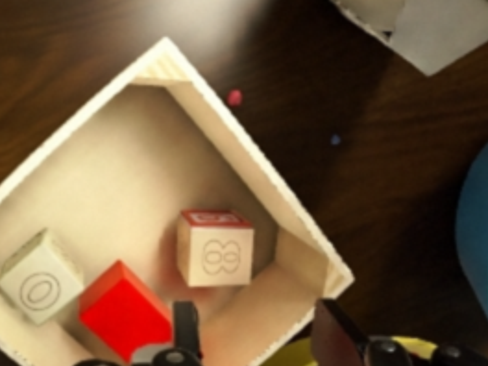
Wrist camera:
The wooden block located at x=37, y=263 sits 210 mm from the camera.
The number block located at x=213, y=252 sits 224 mm from the camera.
The span of the number block located at x=213, y=252 from edge to edge is 37 mm.
